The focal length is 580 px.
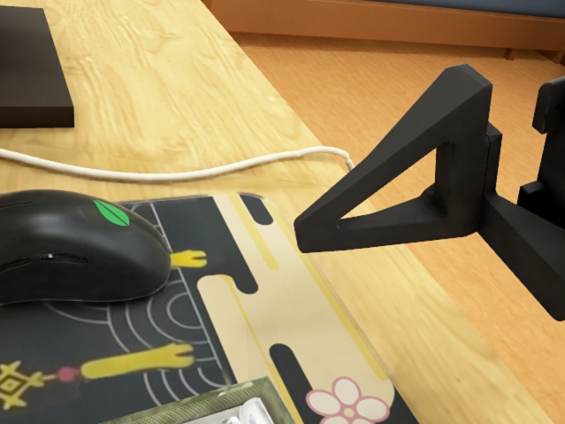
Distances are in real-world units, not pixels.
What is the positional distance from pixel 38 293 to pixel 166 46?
1.222 feet

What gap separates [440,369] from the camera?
0.992 ft

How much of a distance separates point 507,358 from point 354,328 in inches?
52.56

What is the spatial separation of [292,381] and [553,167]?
148mm

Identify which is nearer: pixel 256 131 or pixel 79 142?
pixel 79 142

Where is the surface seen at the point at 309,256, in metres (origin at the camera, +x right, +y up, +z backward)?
(0.017, -0.028, -0.359)

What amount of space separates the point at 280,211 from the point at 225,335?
0.409 feet

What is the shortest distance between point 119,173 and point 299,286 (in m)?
0.14

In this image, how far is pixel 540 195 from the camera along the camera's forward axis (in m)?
0.22

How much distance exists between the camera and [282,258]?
348 millimetres

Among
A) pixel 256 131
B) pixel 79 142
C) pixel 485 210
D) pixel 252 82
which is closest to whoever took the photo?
pixel 485 210

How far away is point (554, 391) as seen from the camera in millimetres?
1426

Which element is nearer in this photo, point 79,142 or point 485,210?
point 485,210

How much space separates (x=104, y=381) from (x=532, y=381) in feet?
4.68

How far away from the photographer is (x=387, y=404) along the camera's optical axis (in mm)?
273

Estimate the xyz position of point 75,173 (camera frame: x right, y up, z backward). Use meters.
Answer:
(-0.134, 0.024, -0.378)

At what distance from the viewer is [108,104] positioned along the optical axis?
0.47 metres

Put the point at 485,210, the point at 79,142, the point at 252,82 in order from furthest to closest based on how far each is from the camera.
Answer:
the point at 252,82 → the point at 79,142 → the point at 485,210

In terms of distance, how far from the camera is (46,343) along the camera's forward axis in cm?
26.3

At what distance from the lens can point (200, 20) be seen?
0.67 m

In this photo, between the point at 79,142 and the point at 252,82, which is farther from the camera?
the point at 252,82

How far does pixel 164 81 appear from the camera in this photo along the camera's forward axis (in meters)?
0.52

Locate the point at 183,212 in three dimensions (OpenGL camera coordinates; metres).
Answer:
(-0.062, -0.001, -0.365)
